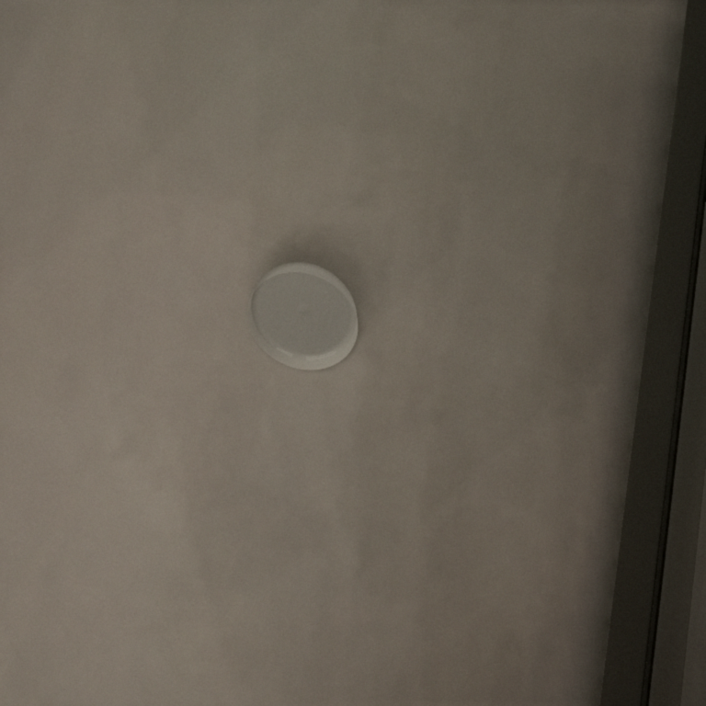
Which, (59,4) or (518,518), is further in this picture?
(59,4)

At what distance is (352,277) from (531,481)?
71 millimetres

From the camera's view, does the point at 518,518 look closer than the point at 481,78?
Yes

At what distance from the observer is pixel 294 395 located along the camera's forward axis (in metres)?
0.36

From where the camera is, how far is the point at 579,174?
1.255 ft

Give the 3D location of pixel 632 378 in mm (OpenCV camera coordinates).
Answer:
(74, 7, 365)

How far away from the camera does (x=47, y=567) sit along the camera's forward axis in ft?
1.10

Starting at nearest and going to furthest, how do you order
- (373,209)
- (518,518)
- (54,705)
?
(54,705) → (518,518) → (373,209)

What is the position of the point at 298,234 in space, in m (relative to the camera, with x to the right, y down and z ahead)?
(-0.015, -0.031, 0.370)

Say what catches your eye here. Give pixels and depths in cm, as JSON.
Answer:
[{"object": "white bottle lid", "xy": [291, 317], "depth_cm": 35.3}]

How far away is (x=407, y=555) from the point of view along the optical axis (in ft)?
1.13

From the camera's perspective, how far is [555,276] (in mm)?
372

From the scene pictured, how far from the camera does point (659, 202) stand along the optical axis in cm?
38.2

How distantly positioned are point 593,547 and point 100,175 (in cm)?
16.2

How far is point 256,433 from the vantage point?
1.154 feet

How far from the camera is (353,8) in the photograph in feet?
1.29

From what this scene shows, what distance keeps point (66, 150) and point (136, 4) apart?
0.160 feet

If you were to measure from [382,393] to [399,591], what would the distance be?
5.1 cm
